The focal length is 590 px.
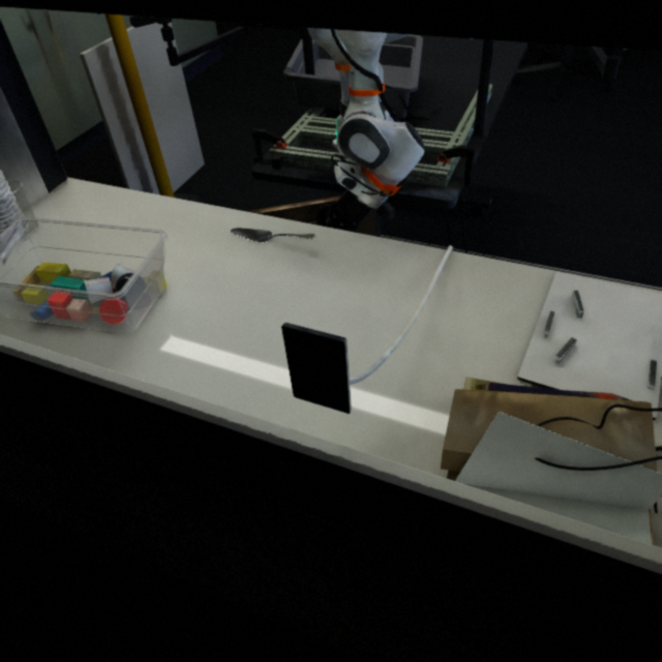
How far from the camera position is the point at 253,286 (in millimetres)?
1159

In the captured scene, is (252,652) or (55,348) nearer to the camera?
(55,348)

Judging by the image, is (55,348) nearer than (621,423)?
No

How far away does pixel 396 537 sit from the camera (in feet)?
2.58

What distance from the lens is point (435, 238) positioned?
2693mm

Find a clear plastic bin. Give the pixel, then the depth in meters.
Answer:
(88, 249), 1.177 meters

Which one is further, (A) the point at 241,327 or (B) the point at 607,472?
(A) the point at 241,327

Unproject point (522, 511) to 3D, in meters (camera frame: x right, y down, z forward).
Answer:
(0.217, 0.204, 0.663)

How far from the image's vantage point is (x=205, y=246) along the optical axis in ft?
4.16

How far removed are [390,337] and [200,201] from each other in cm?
221.8

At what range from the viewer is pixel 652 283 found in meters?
2.37

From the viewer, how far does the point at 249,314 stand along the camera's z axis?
1.10 m

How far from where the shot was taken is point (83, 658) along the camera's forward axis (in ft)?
4.90

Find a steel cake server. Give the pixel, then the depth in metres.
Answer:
(264, 235), 1.279 metres

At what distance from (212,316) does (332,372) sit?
0.54m

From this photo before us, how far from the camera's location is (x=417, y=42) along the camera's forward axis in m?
1.94

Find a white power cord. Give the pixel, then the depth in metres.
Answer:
[411, 323], 0.914 metres

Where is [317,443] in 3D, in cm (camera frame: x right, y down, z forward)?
(-1.8, 14.3, 74.9)

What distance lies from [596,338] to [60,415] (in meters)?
0.91

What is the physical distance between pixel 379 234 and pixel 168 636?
1278 millimetres
